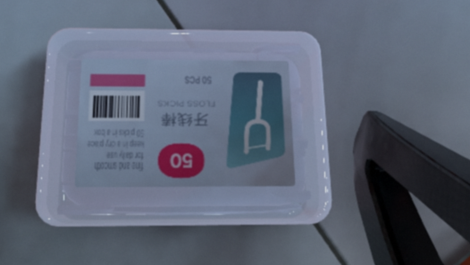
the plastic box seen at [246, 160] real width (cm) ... 5.5
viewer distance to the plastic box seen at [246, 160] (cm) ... 11.0
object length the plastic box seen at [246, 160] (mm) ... 80
